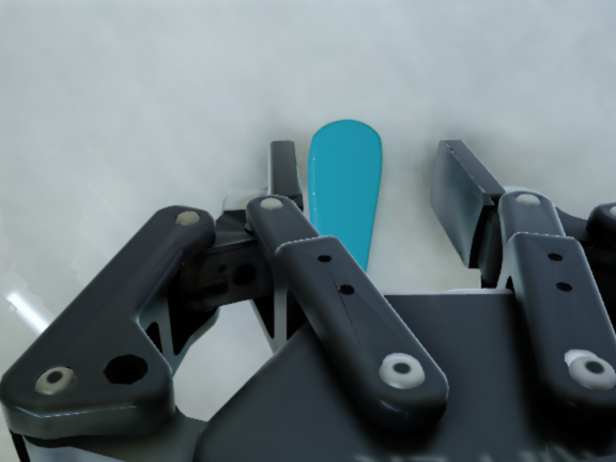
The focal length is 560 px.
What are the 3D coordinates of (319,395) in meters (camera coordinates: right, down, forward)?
(0.002, 0.023, 0.080)

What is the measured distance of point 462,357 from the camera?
0.290ft

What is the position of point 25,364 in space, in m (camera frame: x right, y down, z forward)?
(-0.041, 0.019, 0.079)

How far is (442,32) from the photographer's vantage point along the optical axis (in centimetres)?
17.5

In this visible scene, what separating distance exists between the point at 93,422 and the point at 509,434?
2.22 inches

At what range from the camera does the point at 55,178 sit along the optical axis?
17.1cm

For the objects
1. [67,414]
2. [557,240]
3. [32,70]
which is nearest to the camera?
[67,414]

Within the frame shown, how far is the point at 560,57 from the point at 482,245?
79 millimetres

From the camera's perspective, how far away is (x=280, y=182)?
13.8 centimetres

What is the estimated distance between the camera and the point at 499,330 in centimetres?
9.4

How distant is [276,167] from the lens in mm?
145

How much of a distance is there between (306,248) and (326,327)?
0.064 feet

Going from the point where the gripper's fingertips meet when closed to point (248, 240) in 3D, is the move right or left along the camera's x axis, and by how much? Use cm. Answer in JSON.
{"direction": "left", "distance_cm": 2.9}

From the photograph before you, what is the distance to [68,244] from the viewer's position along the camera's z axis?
0.175m

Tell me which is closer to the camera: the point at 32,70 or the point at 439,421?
the point at 439,421

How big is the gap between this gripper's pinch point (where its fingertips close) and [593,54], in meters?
0.081

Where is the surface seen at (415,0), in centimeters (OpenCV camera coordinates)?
(3.2, -7.0, 17.2)

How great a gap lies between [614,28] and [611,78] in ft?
0.050

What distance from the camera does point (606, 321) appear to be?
0.285ft

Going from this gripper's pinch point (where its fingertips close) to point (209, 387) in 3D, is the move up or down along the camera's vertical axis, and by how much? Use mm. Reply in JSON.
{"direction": "down", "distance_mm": 73}

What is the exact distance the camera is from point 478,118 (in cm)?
18.1

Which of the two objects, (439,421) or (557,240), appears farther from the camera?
(557,240)

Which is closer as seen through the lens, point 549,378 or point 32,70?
point 549,378

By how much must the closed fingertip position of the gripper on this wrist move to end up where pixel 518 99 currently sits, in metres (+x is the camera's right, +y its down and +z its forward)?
(0.050, -0.022, 0.009)

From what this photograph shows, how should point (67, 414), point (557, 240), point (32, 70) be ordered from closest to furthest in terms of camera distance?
point (67, 414), point (557, 240), point (32, 70)

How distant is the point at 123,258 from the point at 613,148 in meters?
0.162
